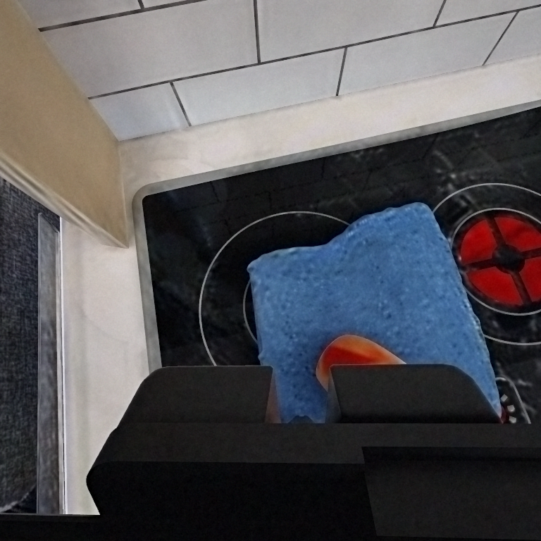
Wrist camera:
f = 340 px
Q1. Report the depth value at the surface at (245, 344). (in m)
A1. 0.173

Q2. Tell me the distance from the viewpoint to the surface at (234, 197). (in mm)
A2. 198

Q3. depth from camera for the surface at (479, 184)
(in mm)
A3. 194

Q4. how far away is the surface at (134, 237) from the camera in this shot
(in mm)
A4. 195

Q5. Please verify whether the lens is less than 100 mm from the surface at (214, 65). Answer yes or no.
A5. No.

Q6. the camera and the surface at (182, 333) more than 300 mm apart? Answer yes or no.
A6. No.

